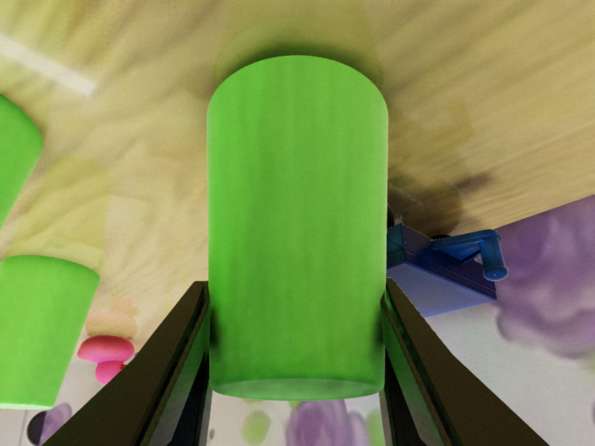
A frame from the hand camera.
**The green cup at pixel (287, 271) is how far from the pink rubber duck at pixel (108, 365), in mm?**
A string stretched from the pink rubber duck at pixel (108, 365) to the green cup at pixel (287, 271) would measure 420mm.

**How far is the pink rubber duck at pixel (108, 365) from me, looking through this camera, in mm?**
The distance between the camera and the pink rubber duck at pixel (108, 365) comes out to 441mm.

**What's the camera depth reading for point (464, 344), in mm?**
The photo places point (464, 344) at a depth of 237mm.

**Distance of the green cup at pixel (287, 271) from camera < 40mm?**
No

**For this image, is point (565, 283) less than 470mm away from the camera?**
Yes

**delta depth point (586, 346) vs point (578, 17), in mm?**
How much farther point (586, 346) is than point (578, 17) from the camera: 75mm.

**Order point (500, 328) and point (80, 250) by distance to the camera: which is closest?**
Between point (500, 328) and point (80, 250), the one more in the foreground is point (500, 328).

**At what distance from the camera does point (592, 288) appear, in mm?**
Point (592, 288) is at a depth of 197mm.

